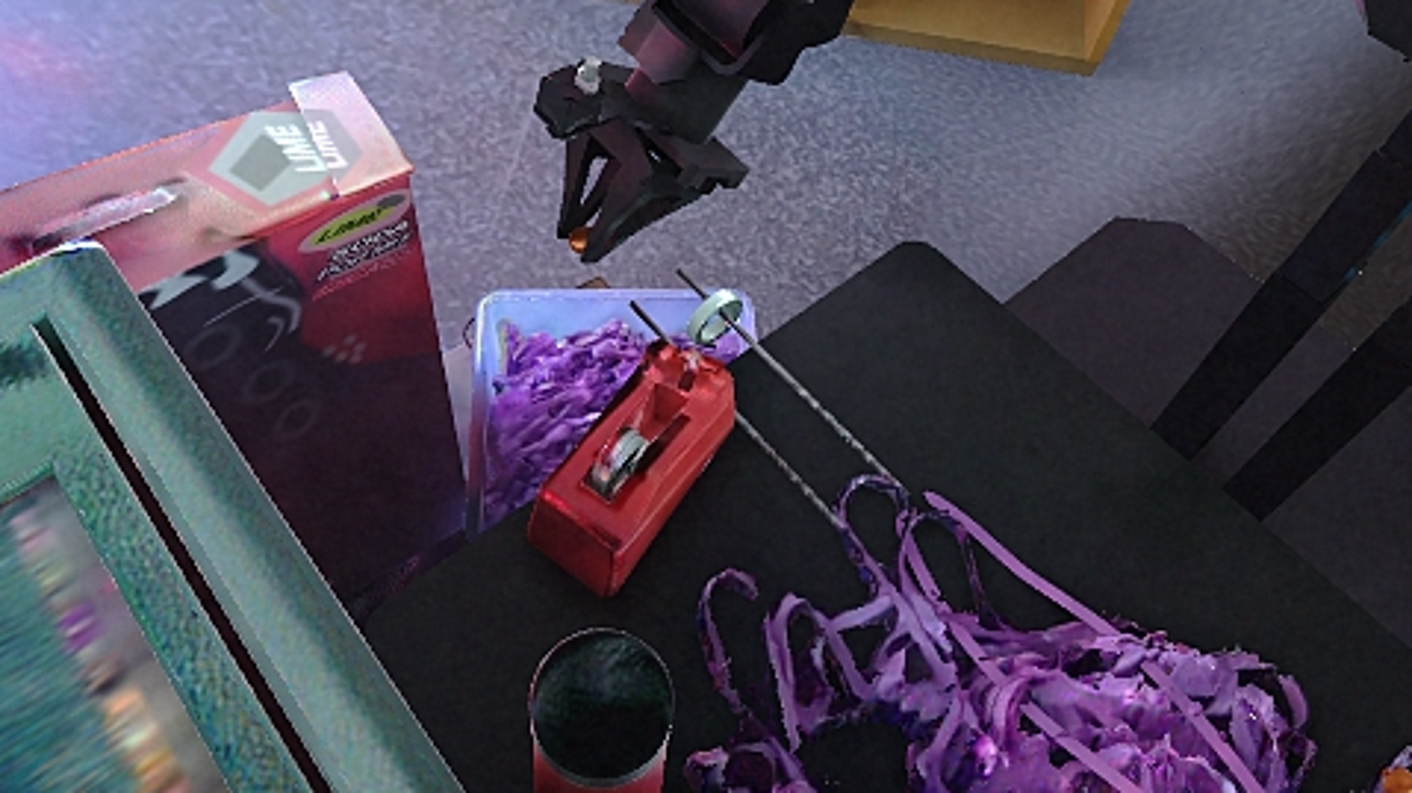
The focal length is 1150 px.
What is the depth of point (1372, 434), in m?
1.366
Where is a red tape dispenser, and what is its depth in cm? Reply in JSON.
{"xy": [626, 523], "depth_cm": 64.8}
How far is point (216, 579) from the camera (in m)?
0.516
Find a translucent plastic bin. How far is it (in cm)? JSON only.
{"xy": [570, 319], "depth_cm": 126.5}
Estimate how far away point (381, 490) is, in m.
1.022
